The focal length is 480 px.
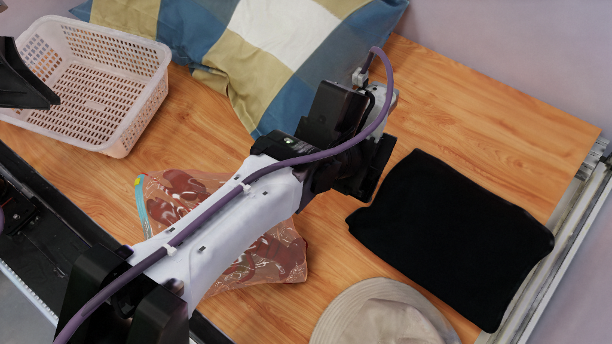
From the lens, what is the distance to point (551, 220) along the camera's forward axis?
868 mm

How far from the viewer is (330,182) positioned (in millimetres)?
540

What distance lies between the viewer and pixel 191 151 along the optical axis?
3.161 ft

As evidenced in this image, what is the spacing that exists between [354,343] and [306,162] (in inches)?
12.26

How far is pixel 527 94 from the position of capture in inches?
37.48

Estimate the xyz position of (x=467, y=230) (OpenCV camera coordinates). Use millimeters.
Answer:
(277, 100, 821)

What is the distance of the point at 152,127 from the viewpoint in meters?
1.002

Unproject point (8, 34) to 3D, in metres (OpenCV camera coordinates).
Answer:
(-0.690, -0.318, 1.113)

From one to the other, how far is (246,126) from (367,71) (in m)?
0.339

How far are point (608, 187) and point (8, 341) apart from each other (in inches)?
43.13

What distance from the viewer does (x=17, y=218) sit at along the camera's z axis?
88.7cm

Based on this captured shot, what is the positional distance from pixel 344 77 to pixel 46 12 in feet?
2.529

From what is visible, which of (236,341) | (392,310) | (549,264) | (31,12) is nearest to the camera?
(392,310)

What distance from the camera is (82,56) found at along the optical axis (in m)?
1.120

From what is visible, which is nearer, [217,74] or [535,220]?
[535,220]

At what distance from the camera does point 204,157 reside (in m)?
0.953

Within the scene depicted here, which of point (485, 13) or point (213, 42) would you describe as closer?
point (485, 13)
